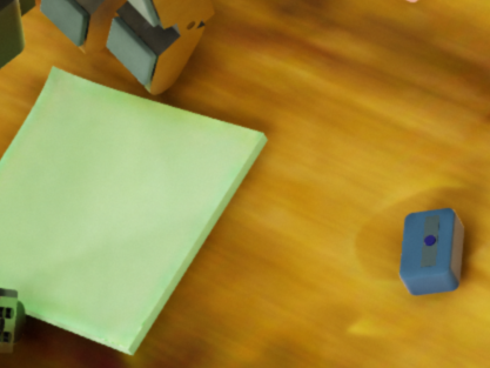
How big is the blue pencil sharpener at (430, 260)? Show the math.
Actual span ≈ 2.9 cm
Edges: (428, 293), (435, 209)
Span in the image = √((435 - 428)² + (293 - 209)²) = 84 px
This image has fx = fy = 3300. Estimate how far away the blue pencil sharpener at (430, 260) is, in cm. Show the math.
Depth = focal length × actual span / span in the image = 3300 × 2.9 / 84 = 113.9 cm
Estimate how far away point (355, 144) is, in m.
1.14
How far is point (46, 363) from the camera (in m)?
1.14
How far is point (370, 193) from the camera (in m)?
1.12
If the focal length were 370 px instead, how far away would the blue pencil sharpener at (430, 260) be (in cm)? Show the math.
Depth = focal length × actual span / span in the image = 370 × 2.9 / 84 = 12.8 cm
